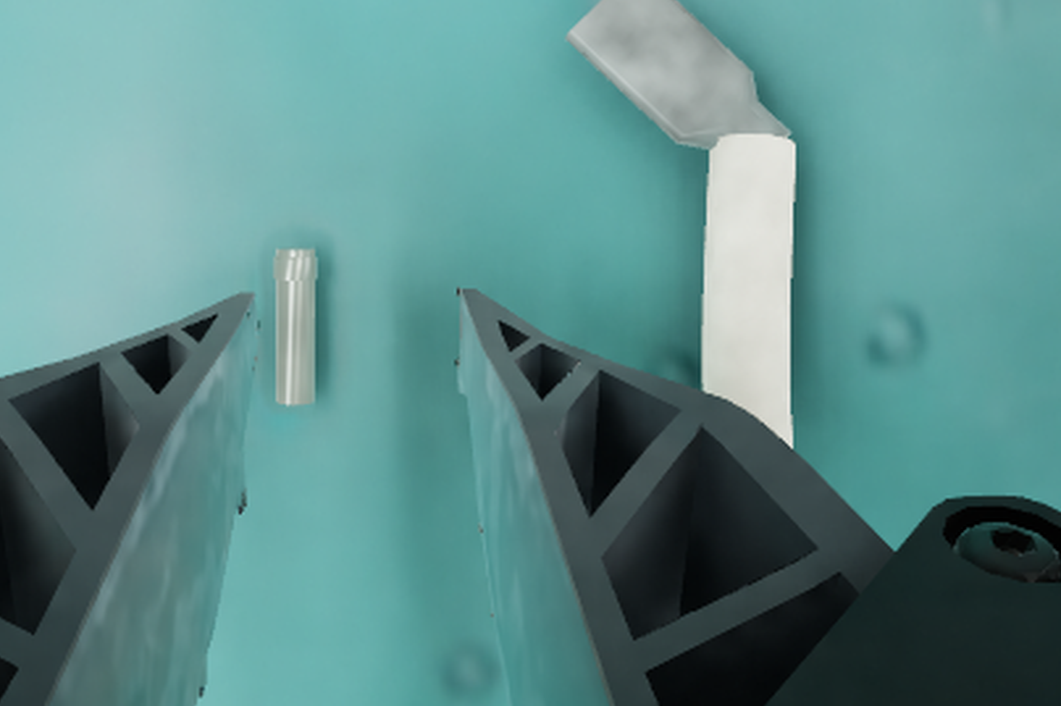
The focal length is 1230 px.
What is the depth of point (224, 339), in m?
0.100
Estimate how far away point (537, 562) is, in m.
0.074
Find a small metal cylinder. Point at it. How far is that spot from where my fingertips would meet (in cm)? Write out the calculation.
Where the fingertips would meet: at (361, 369), depth ≈ 12.4 cm
Small metal cylinder: at (292, 376), depth ≈ 14.7 cm
Ahead = object depth − fingertip depth = 14.7 − 12.4 = 2.3 cm
Right of the fingertips ≈ -0.9 cm
Down from the fingertips ≈ 0.3 cm
Total distance = √(ahead² + right² + down²) = √(2.3² + (-0.9)² + 0.3²) = 2.5 cm
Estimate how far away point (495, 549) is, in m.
0.092
